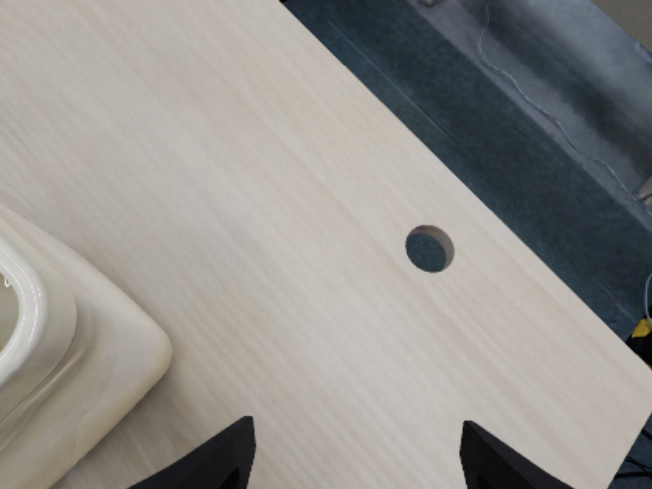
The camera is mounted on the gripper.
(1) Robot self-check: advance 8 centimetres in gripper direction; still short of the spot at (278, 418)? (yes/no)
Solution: Yes.
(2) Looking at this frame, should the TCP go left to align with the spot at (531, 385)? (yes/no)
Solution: No.
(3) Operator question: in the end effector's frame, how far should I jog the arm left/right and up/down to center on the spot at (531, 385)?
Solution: Right 15.6 centimetres, down 9.7 centimetres.
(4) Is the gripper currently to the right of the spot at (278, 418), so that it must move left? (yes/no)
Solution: Yes.
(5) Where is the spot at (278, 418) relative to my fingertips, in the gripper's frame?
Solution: Left 6.0 centimetres, down 9.6 centimetres, forward 11.8 centimetres.
